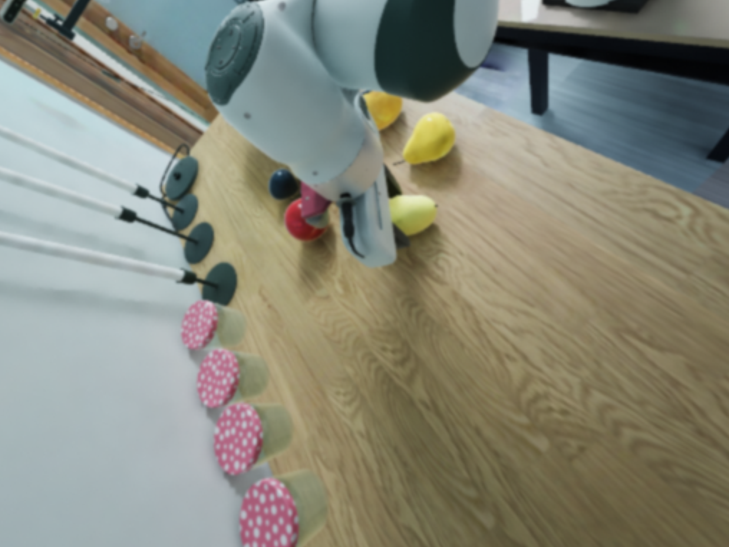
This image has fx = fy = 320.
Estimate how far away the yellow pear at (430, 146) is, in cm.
49.7
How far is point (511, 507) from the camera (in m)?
0.34
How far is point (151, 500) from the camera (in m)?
0.36
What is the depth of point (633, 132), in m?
1.08
